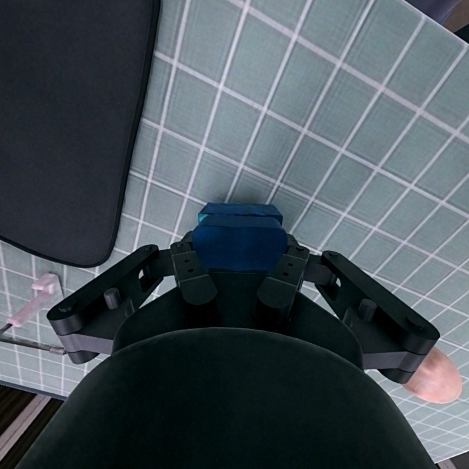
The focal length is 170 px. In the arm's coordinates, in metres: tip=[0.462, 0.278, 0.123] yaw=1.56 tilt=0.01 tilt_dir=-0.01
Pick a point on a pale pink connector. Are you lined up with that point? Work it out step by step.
Pale pink connector: at (50, 284)
Going straight down, the gripper lands at: (240, 225)
Gap right in the image: about -0.238 m
Gap up in the image: about -0.085 m
Image right, in the arm's axes = (cos(yaw), sin(yaw)) = (cos(1.56), sin(1.56)) = (0.011, 1.000)
Image up, in the arm's axes = (-sin(yaw), cos(yaw)) = (-1.000, 0.011)
Move = gap right * image right + gap up * image up = -0.238 * (0.011, 1.000) + (-0.085) * (-1.000, 0.011) = (0.082, -0.239) m
Target = tip + move = (0.462, 0.278) + (0.082, -0.239) = (0.544, 0.039) m
Distance to move = sqrt(0.082^2 + (-0.239)^2) = 0.253 m
Lined up (within 0.02 m)? 0.253 >= 0.02, so no
